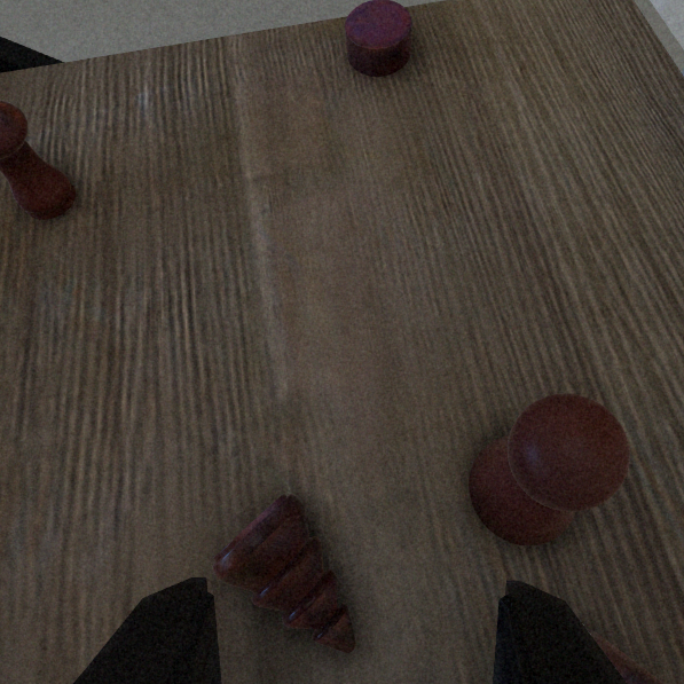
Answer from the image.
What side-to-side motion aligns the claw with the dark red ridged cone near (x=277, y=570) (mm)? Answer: Roughly 26mm left for the dark red ridged cone near (x=277, y=570).
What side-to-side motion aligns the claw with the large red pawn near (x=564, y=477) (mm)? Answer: Roughly 51mm right for the large red pawn near (x=564, y=477).
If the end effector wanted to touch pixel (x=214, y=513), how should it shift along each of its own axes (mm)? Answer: In the end effector's own frame, reaching pixel (x=214, y=513) takes a move of 54mm left, 40mm down and 93mm forward.
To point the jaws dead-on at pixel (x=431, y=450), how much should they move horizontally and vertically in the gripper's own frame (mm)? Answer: To line the gripper up with pixel (x=431, y=450) in its own frame, it should move 26mm right and 21mm down.
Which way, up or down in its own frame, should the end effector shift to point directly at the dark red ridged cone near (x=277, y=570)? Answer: In the gripper frame, the vertical direction toward the dark red ridged cone near (x=277, y=570) is down.
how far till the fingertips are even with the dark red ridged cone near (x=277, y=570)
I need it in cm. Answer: It's 6.0cm.
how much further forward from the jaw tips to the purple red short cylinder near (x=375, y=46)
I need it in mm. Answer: 231mm or so.
